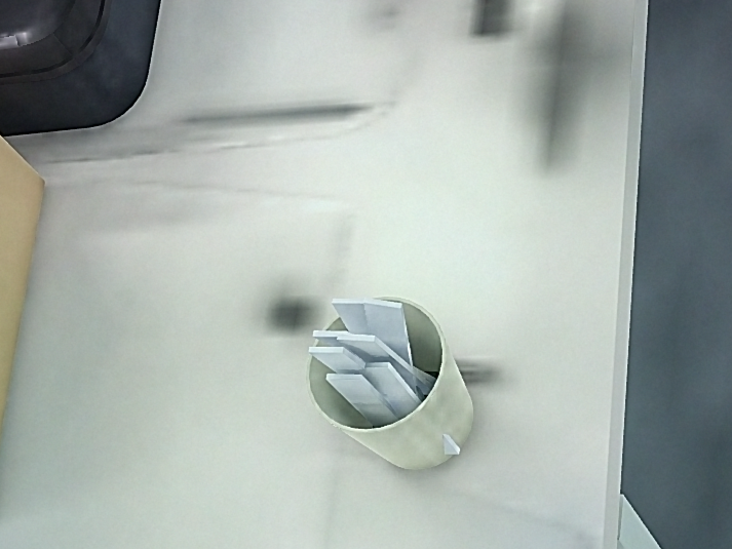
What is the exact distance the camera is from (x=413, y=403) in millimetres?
1024

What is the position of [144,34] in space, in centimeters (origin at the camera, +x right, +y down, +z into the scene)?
(-12.9, -14.0, 125.2)

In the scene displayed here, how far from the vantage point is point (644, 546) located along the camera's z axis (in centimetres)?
109.1

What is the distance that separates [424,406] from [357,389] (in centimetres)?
3.2

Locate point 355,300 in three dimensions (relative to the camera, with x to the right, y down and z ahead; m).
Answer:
(-0.005, 0.012, 1.014)

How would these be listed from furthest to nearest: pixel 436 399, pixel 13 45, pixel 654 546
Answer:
pixel 13 45 → pixel 654 546 → pixel 436 399

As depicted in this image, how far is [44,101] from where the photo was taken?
1.228m

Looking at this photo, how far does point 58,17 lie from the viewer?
1.178 m

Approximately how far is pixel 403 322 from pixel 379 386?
0.035m

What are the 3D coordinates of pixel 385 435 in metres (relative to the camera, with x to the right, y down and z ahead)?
(0.009, 0.076, 1.019)

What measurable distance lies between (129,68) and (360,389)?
1.023 ft

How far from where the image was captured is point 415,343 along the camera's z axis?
1.074 m

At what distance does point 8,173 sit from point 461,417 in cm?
31.6

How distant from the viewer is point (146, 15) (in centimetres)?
125.6

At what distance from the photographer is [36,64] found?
1193 mm

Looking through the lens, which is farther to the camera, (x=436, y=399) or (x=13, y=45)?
(x=13, y=45)

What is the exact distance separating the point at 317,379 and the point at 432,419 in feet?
0.203

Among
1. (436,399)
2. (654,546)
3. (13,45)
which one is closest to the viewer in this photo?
(436,399)

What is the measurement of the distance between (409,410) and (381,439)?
2.0 centimetres

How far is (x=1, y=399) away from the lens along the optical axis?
117.9 centimetres

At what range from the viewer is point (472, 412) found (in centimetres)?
107.7

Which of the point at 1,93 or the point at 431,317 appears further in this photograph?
the point at 1,93

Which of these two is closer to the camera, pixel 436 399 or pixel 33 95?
pixel 436 399
